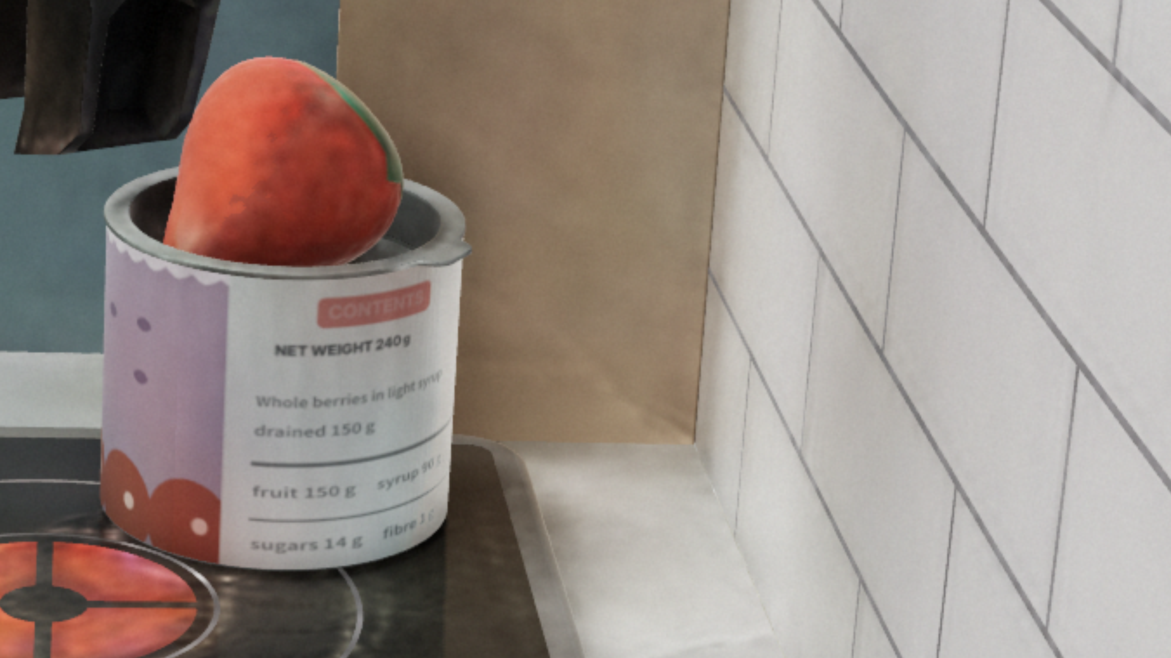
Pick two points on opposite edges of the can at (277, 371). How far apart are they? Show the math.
Physical size ~ 6.2 cm
Opposite edges: (102, 362), (454, 381)
Size in the image = sqrt((454 - 102)**2 + (381 - 362)**2) = 353 px
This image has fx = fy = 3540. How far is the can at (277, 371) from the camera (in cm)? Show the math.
Depth = focal length * physical size / size in the image = 3540 * 6.2 / 353 = 62.2 cm
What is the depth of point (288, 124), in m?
0.607
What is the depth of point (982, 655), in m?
0.475
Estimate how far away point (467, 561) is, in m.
0.625
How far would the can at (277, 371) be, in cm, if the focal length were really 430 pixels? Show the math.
Depth = focal length * physical size / size in the image = 430 * 6.2 / 353 = 7.6 cm
